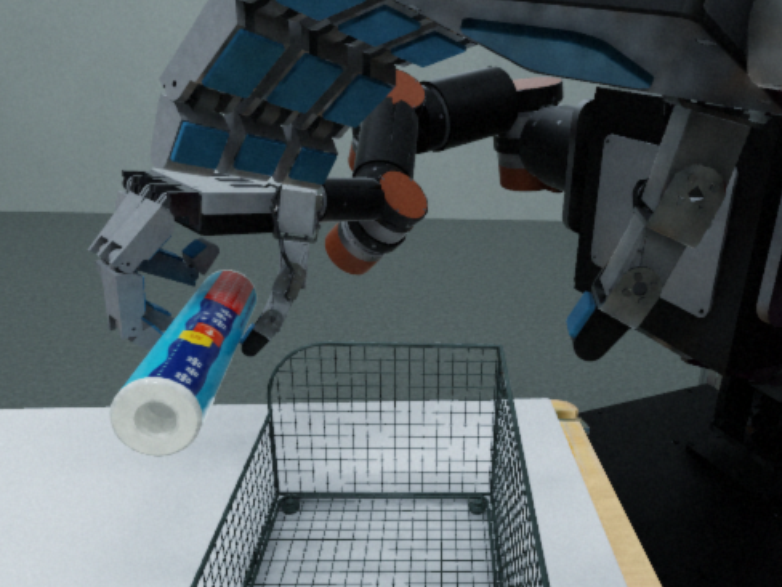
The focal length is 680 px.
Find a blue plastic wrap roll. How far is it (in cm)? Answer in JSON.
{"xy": [175, 392], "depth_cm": 45.3}
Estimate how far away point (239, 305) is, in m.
0.649
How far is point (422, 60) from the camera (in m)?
0.318
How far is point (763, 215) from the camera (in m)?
0.692
